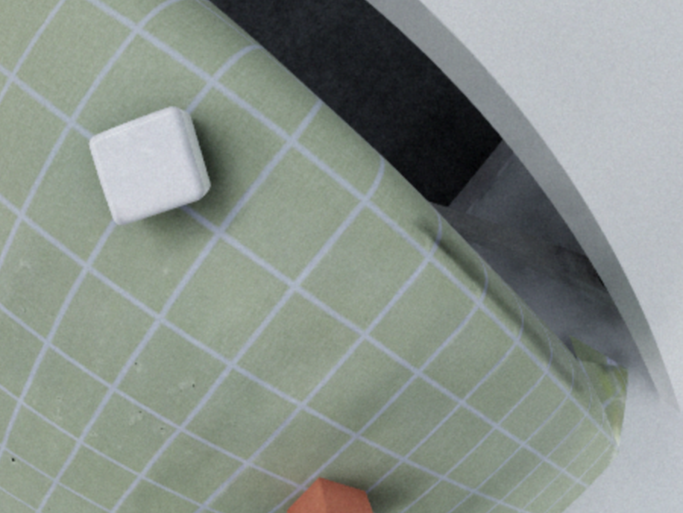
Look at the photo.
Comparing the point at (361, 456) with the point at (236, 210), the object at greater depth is the point at (361, 456).
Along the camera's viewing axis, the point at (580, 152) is 17cm out.
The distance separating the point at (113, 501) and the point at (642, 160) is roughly 37cm.
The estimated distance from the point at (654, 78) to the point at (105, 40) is 29cm.
